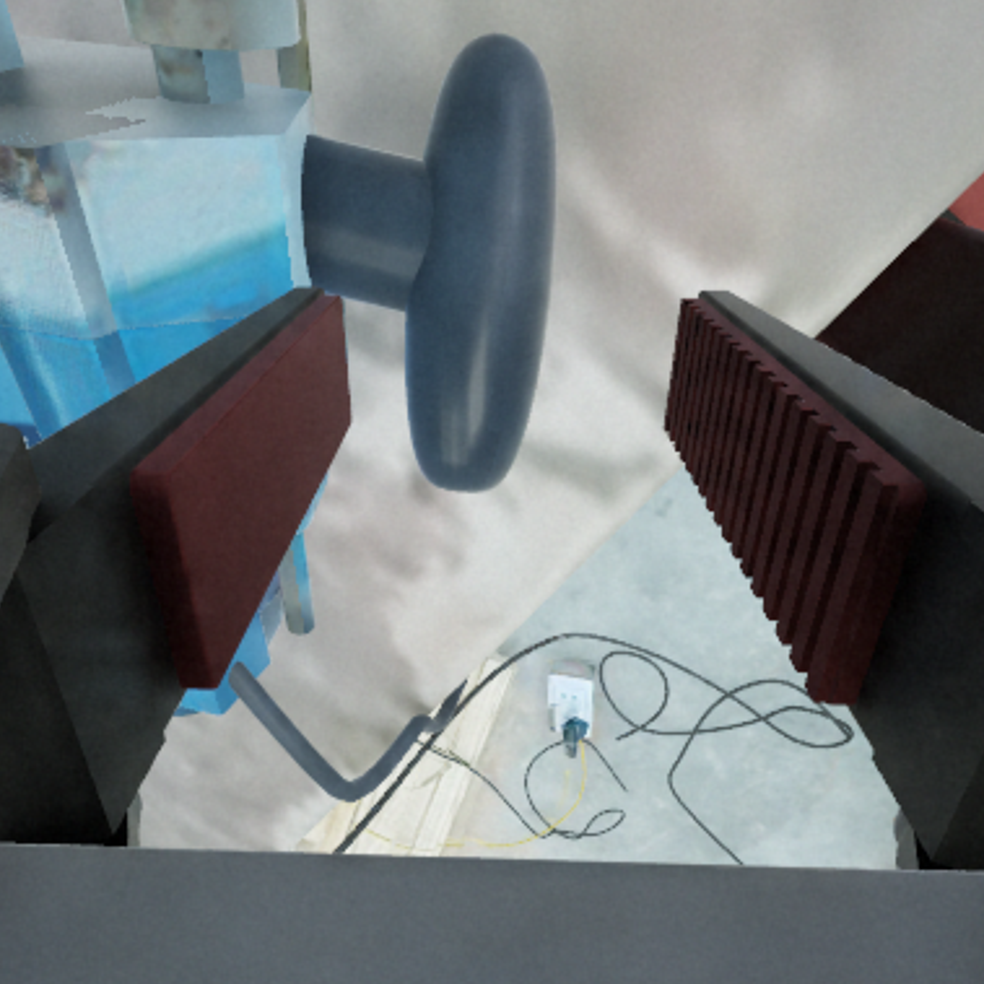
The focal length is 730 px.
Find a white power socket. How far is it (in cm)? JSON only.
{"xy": [577, 676], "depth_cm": 121.3}
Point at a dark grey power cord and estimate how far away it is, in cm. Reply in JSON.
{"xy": [299, 746], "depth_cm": 24.6}
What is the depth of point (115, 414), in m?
0.063
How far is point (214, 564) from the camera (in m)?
0.064
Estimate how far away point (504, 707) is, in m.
1.334
